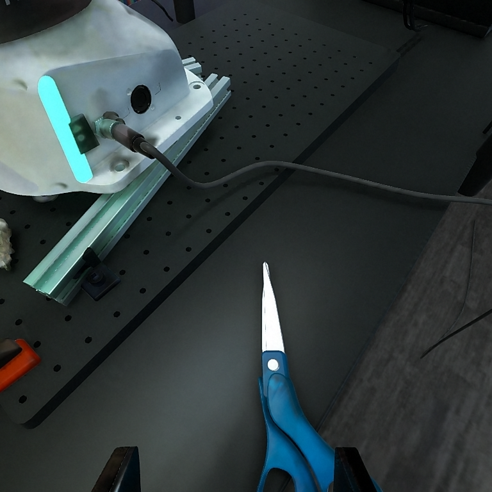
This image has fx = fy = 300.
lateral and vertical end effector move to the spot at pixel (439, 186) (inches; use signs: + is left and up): [-8.3, 4.0]
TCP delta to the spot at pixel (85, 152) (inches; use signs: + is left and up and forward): [4.7, 4.9, 5.7]
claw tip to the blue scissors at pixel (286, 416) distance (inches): 4.1
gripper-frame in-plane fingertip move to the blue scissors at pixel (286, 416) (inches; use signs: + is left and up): [-1.2, -2.0]
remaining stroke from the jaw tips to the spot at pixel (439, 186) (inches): 9.3
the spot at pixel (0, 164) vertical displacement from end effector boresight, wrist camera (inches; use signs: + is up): 4.5
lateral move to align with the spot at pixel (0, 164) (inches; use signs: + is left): 7.2
